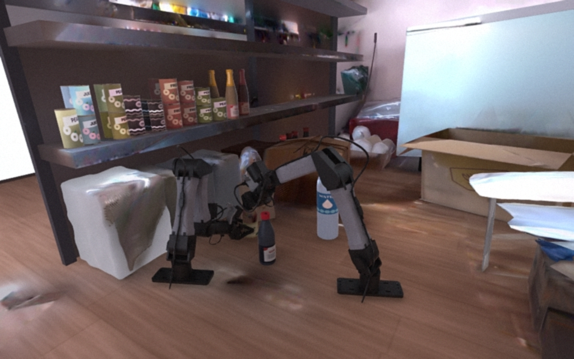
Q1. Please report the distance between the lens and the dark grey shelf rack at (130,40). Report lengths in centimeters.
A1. 100.9cm.

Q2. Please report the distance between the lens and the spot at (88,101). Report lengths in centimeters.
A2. 99.3cm.

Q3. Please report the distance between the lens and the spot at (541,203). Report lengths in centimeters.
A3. 131.4cm.

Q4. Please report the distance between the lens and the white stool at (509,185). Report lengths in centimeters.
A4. 97.6cm.

